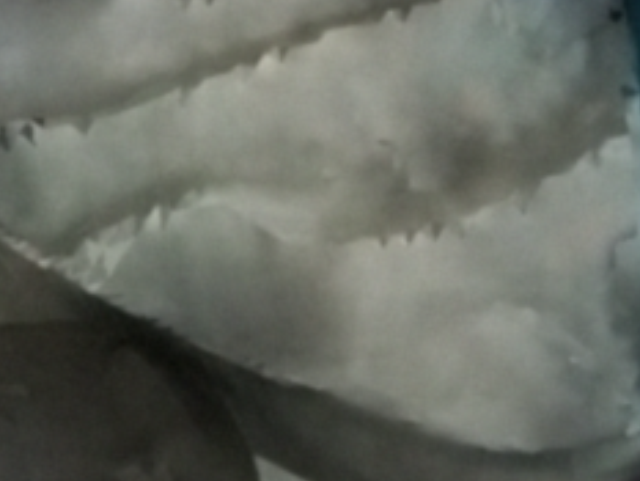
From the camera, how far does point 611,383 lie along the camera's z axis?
316 mm

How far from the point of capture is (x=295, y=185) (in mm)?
330

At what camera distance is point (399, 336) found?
31.6 centimetres

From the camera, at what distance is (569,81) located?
333 mm

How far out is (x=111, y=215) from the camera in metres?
0.330

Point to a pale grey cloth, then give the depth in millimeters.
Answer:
[377,256], 318 millimeters

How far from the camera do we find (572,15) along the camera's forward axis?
0.336 m

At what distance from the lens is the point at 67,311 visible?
339mm

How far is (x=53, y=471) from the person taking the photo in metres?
0.325
